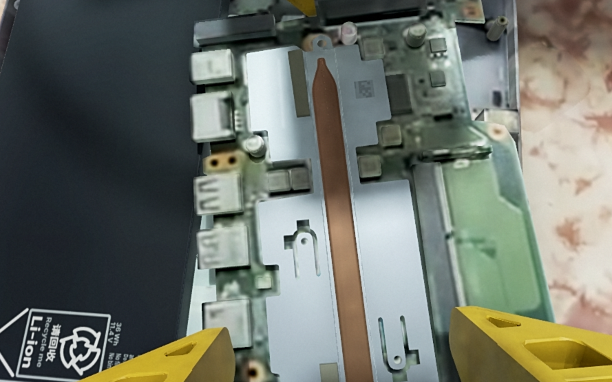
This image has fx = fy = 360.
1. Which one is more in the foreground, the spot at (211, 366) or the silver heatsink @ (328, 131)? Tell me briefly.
Pretty sure it's the spot at (211, 366).
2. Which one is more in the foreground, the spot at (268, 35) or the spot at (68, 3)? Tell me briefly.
Pretty sure it's the spot at (268, 35).
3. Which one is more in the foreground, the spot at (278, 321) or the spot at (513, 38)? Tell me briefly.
Pretty sure it's the spot at (278, 321).
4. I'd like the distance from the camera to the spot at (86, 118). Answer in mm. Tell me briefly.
The depth is 138 mm.
